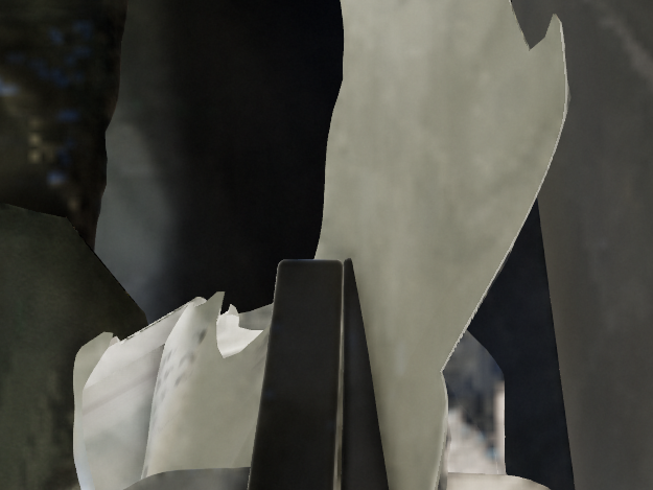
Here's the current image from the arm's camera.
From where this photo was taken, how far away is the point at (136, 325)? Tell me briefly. 29 cm from the camera.
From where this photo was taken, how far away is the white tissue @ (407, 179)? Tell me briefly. 8 cm from the camera.
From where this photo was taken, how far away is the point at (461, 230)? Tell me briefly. 7 cm from the camera.
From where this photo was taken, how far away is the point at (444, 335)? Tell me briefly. 7 cm from the camera.
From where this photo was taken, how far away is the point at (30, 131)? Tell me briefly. 33 cm from the camera.
